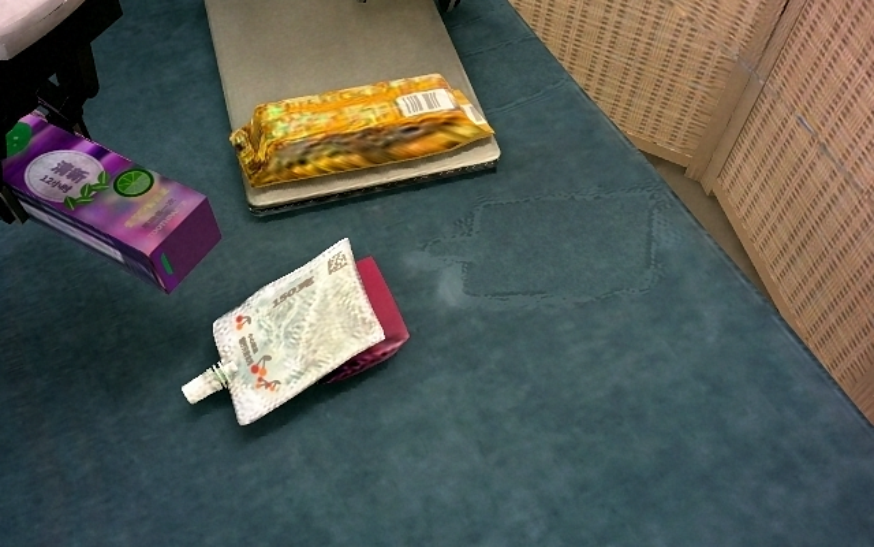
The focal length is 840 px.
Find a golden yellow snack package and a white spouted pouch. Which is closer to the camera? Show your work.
Golden yellow snack package: pixel (409, 130), depth ~ 66.1 cm
White spouted pouch: pixel (279, 352), depth ~ 57.0 cm
Compare the depths: 57.0 < 66.1
Answer: white spouted pouch
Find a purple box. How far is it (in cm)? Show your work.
Location: (150, 214)
Endpoints: (81, 247), (128, 159)
Size in the image = sqrt((128 - 81)**2 + (247 - 159)**2) = 100 px
Actual size ~ 6.5 cm
Depth = focal length * actual size / size in the image = 840 * 6.5 / 100 = 54.6 cm
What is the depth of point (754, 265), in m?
1.548
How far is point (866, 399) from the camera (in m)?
1.301
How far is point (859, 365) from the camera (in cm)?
130.8
